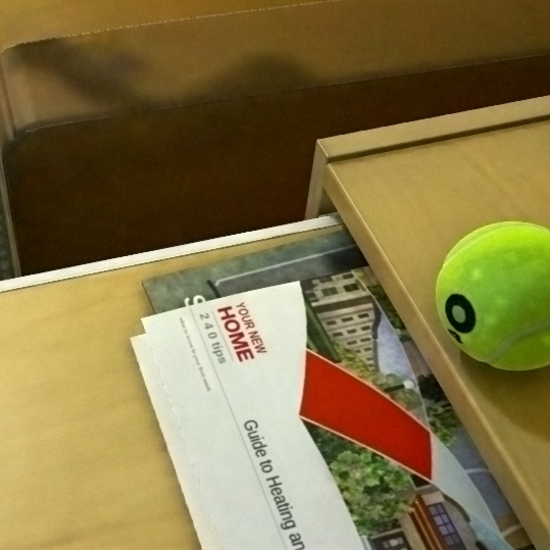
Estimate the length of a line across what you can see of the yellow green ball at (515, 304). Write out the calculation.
Actual size ≈ 6.5 cm
Opposite edges: (515, 221), (515, 370)
Apparent size = 370 - 221 = 149 px
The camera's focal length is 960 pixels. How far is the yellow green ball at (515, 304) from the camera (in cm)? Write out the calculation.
Depth = focal length · actual size / apparent size = 960 · 6.5 / 149 = 41.9 cm
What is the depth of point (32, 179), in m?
0.661
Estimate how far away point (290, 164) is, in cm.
70.7
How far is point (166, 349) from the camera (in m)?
0.496
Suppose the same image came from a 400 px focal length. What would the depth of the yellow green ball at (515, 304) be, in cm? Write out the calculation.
Depth = focal length · actual size / apparent size = 400 · 6.5 / 149 = 17.4 cm
